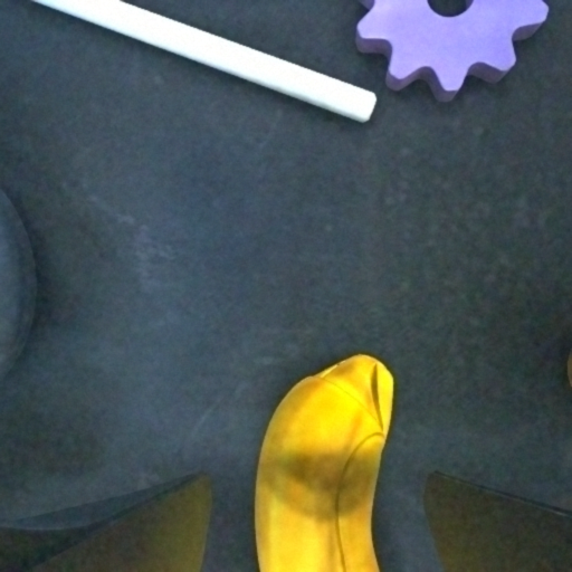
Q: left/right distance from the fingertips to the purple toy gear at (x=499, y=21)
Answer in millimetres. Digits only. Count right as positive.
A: 51
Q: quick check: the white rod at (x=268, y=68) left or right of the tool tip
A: left
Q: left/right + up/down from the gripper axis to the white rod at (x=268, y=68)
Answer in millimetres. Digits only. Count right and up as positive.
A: (-13, 96)
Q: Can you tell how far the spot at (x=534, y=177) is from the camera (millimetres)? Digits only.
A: 134
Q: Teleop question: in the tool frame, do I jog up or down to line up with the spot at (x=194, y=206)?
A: up
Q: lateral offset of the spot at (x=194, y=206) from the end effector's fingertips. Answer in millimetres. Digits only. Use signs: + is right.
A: -38
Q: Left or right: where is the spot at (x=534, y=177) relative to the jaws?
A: right
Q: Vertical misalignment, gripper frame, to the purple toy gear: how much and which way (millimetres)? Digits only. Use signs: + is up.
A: 108
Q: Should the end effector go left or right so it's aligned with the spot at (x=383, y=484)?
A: right
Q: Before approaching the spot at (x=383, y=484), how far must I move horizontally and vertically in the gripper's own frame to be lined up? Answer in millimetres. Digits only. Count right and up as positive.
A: (23, -24)
